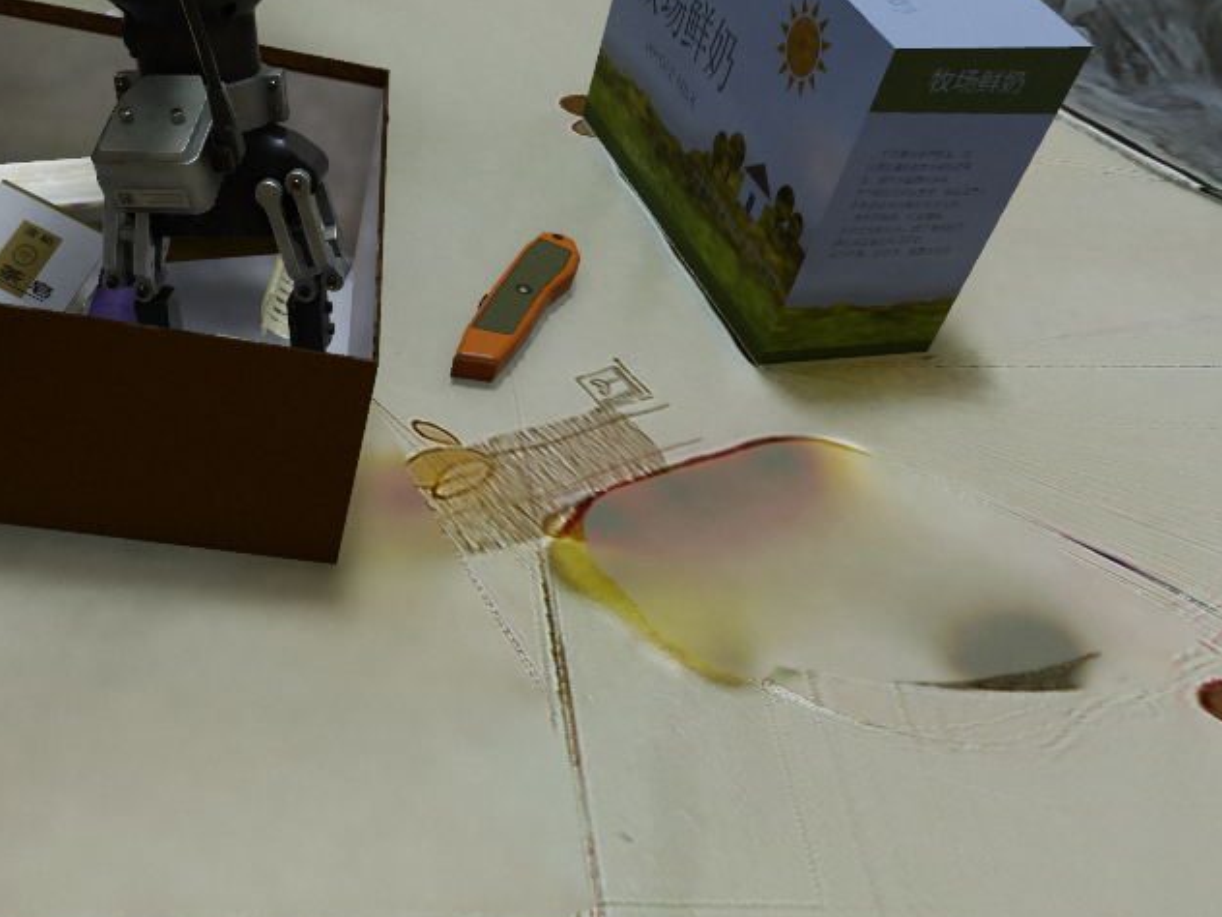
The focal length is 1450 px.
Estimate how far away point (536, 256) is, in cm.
83.1
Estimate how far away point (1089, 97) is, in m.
1.186
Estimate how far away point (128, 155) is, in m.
0.531
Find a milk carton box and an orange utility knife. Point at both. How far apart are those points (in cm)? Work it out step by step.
Milk carton box: pixel (855, 159), depth ≈ 73.7 cm
Orange utility knife: pixel (494, 325), depth ≈ 77.6 cm
Offset across the image ≈ 20.1 cm
Depth offset = 77.6 − 73.7 = 3.9 cm
Straight-line distance = √(offset across the image² + depth offset²) = √(20.1² + 3.9²) = 20.5 cm
